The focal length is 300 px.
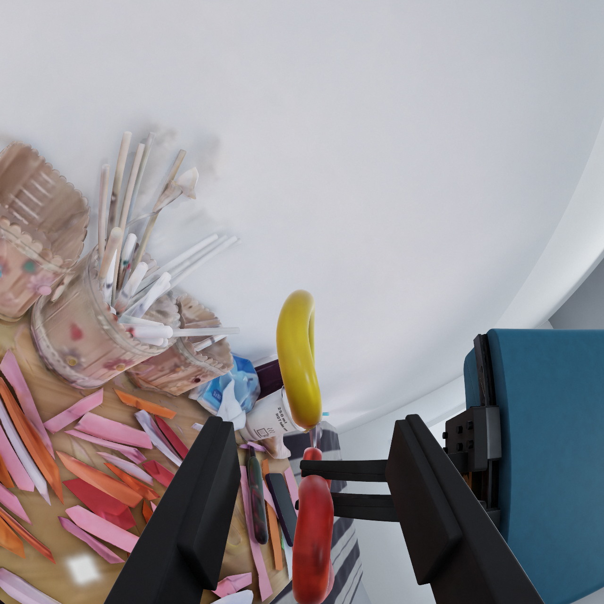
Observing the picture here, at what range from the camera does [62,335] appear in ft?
0.608

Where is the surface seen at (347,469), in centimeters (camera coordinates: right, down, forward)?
(1.8, 6.6, 10.5)

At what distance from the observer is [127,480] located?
0.705 ft

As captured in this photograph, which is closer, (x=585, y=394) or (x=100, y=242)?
(x=585, y=394)

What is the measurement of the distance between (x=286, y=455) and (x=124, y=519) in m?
0.449

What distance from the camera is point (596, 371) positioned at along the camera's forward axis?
94 millimetres

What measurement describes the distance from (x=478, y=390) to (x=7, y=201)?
0.364 m

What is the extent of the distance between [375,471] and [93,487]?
0.769ft

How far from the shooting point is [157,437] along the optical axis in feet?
0.952

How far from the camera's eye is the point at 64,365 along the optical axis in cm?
19.4

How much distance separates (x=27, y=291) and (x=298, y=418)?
0.717 feet

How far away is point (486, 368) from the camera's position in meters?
0.117

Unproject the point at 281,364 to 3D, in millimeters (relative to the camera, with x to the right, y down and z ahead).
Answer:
(-5, 16, 77)

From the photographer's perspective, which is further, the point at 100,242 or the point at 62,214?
the point at 62,214

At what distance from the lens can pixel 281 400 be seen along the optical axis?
1.583 feet

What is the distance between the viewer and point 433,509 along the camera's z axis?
45 mm

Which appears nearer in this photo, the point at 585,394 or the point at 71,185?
the point at 585,394

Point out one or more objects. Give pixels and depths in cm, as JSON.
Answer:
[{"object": "orange strip", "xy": [41, 461], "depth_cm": 14.0}, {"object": "white marker pen", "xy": [140, 270], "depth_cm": 20.4}]
